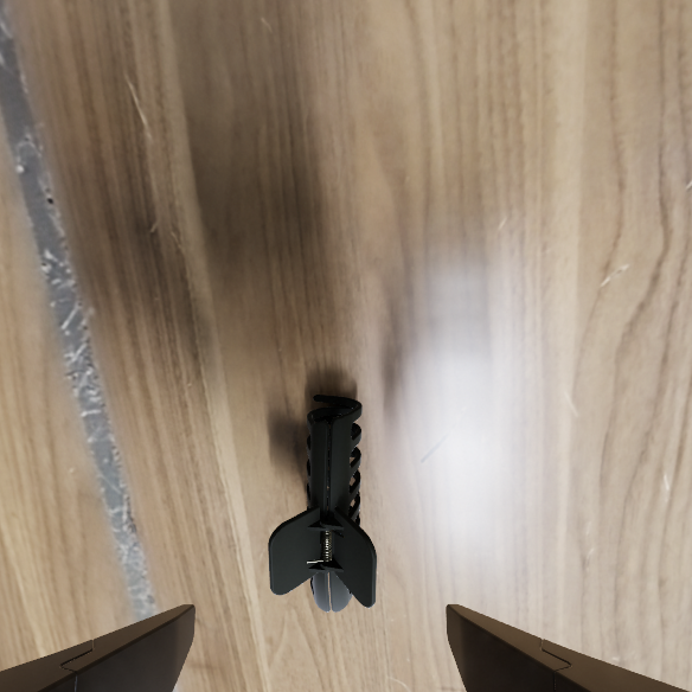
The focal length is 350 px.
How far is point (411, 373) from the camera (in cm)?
17.7
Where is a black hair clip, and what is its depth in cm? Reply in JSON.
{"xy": [315, 531], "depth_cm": 15.5}
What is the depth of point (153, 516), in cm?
21.8
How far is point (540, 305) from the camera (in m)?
0.161
